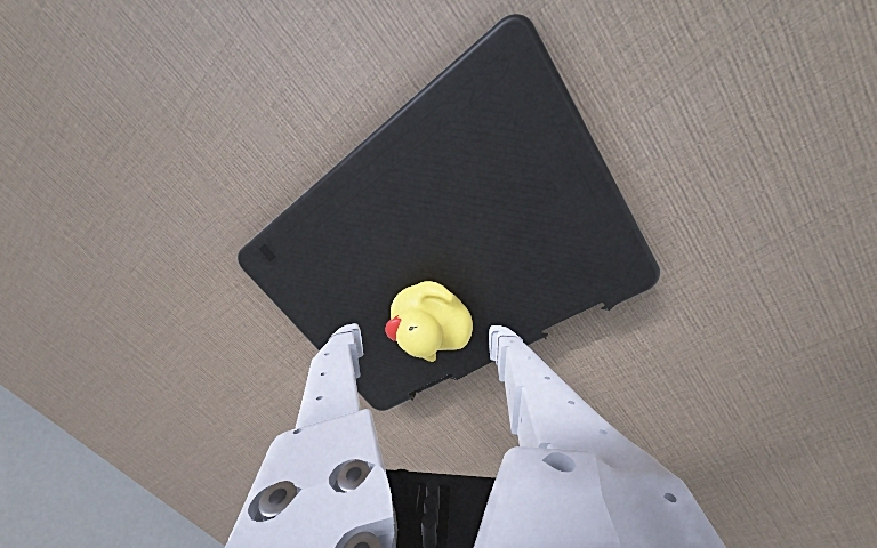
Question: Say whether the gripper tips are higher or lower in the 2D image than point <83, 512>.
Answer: higher

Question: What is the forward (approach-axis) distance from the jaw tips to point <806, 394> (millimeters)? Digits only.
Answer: 29

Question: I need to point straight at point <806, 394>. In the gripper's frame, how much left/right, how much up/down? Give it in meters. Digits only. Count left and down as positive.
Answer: [-0.169, 0.044]

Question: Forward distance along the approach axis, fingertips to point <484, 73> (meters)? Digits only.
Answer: 0.014

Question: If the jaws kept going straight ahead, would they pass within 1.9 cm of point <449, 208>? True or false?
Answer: false

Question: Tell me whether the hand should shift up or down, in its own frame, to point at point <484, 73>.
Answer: up

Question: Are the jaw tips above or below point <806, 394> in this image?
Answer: above

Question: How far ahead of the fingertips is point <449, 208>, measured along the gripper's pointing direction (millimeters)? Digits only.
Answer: 15

